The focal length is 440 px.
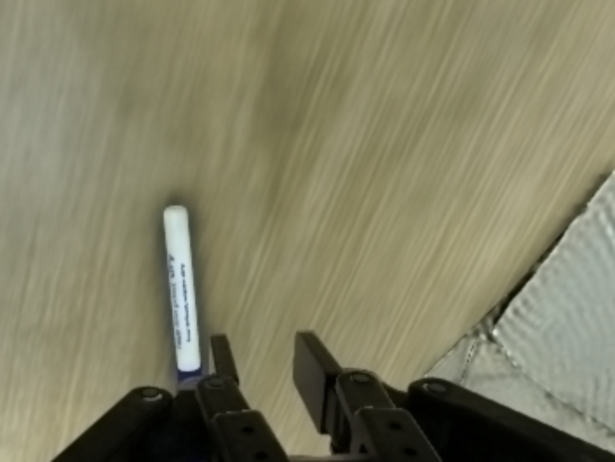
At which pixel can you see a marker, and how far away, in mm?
[185,326], 189 mm

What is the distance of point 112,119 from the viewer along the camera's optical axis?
175mm

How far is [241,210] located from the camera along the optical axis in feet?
0.66

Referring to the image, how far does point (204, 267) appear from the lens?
0.20m

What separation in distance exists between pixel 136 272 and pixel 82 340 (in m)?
0.04

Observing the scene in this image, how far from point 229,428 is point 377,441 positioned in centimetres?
3.1

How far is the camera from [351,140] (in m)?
0.22

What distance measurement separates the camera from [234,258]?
20.5cm

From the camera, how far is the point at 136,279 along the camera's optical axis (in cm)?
18.9

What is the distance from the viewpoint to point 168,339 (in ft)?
0.65

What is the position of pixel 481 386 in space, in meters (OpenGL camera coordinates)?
(0.088, -0.090, -0.268)

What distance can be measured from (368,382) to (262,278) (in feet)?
0.31

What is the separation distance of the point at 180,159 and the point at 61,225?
0.193 feet

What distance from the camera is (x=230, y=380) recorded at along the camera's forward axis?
11.9cm

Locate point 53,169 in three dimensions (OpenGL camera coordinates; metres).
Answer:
(-0.107, 0.025, -0.168)
